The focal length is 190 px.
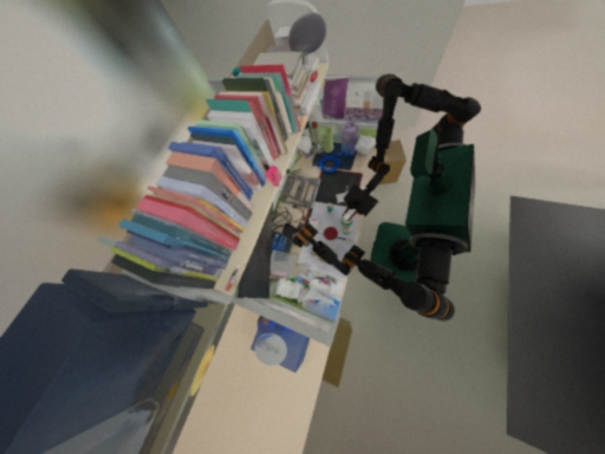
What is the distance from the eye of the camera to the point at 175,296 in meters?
0.523

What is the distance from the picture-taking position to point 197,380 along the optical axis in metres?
0.554

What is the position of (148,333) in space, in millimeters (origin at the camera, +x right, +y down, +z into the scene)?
(-390, 270, 468)

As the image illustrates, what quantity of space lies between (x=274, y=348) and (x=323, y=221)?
729 mm

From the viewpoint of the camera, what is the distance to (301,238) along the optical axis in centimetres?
71.9

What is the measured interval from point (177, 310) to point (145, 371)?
15.7 cm

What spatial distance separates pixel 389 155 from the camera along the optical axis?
5.660 ft

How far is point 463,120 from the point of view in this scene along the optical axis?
766 millimetres

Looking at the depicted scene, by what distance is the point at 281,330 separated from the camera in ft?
2.893

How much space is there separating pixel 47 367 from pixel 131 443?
324 millimetres

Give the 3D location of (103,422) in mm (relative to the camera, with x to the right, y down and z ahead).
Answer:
(-462, 454, 429)

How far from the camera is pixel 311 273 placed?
108.1 cm

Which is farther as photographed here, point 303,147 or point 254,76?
point 303,147

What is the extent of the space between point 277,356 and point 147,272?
60.2 cm

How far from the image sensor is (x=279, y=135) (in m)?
0.726

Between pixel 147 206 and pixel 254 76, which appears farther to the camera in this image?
pixel 254 76

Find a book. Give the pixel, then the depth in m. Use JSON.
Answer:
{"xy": [168, 263], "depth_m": 0.467}

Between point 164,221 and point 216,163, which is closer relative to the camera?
point 164,221
